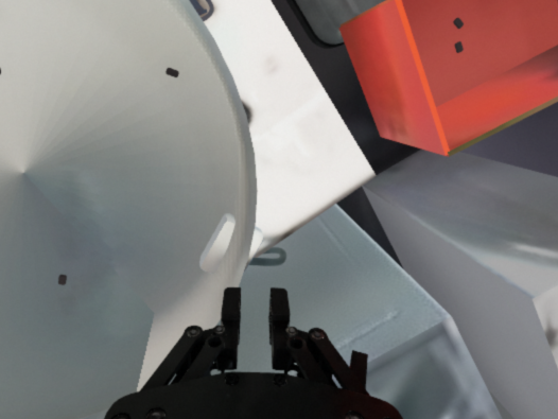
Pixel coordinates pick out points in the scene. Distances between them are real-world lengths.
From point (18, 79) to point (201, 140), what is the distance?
0.108 metres

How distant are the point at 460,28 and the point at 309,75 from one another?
0.116 meters

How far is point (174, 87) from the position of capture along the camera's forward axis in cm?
21.3

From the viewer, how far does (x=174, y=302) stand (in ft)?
0.843

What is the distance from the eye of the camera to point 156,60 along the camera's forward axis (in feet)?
0.677

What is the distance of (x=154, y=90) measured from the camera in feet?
0.690

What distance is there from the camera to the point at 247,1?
28.2 cm

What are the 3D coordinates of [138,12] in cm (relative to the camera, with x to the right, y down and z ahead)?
(-8.1, -11.4, 19.8)

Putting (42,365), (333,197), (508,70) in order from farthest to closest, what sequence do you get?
(333,197), (508,70), (42,365)

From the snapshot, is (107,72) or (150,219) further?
(150,219)

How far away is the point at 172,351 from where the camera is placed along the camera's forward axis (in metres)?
0.132

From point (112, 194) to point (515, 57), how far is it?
0.310 m

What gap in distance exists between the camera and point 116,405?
10.8 cm

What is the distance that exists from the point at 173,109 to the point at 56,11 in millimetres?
81

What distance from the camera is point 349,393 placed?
0.392ft

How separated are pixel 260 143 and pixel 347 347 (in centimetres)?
22.6

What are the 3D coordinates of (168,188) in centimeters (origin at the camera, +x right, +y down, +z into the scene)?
(-7.3, -1.4, 23.0)

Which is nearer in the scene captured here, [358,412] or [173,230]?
[358,412]

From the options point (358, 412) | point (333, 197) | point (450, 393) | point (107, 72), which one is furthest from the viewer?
point (450, 393)

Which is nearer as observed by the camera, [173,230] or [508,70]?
[173,230]

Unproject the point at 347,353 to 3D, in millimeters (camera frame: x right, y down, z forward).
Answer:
(68, 145, 369)

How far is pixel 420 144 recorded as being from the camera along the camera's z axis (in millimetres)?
230

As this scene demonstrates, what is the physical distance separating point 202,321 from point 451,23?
269 mm
